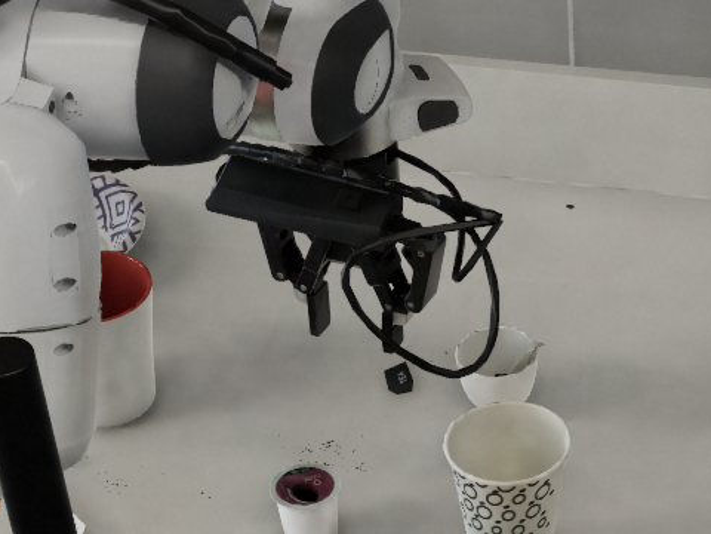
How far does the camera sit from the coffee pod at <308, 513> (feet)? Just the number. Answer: 8.2
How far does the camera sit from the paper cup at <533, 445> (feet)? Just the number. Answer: 8.2
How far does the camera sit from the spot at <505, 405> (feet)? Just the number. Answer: 8.1
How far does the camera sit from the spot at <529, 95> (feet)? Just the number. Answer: 9.3
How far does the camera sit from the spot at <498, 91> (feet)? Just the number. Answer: 9.3
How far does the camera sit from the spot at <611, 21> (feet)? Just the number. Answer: 9.1
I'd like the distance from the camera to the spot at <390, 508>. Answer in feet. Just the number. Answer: 8.4
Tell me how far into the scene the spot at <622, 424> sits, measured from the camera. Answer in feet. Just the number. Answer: 8.6
